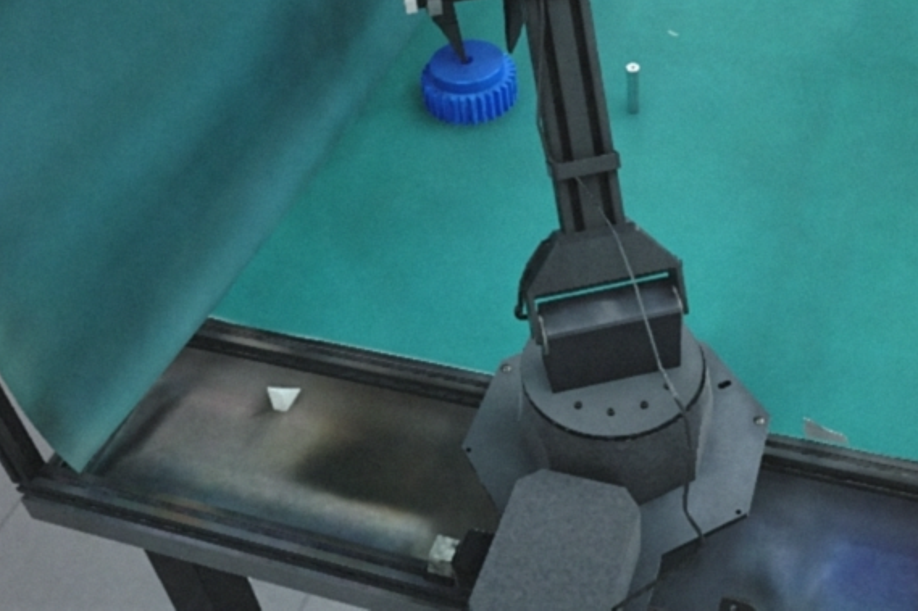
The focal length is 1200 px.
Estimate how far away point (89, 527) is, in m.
0.908
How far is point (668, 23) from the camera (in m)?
1.308
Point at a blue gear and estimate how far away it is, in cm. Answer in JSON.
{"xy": [442, 84], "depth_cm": 119.1}
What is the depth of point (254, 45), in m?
1.060
